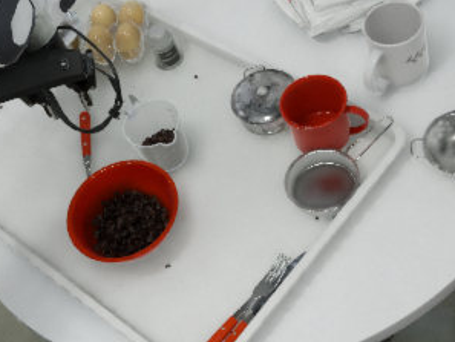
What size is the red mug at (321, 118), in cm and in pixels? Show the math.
True size ≈ 11.3 cm
Opposite edges: (291, 84), (345, 145)
Apparent size = √((345 - 291)² + (145 - 84)²) = 81 px
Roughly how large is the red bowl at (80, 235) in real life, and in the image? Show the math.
True size ≈ 16.2 cm
Opposite edges: (82, 253), (165, 170)
Apparent size = √((165 - 82)² + (253 - 170)²) = 117 px
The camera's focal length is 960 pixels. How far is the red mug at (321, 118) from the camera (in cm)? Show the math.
Depth = focal length × true size / apparent size = 960 × 11.3 / 81 = 133.9 cm
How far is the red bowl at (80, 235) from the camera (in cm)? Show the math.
Depth = focal length × true size / apparent size = 960 × 16.2 / 117 = 132.9 cm
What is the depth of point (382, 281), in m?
1.213
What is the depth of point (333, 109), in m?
1.363
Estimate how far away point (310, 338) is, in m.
1.202
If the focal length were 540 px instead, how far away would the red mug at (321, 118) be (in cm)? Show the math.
Depth = focal length × true size / apparent size = 540 × 11.3 / 81 = 75.3 cm
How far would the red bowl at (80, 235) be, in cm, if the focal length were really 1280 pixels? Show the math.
Depth = focal length × true size / apparent size = 1280 × 16.2 / 117 = 177.2 cm
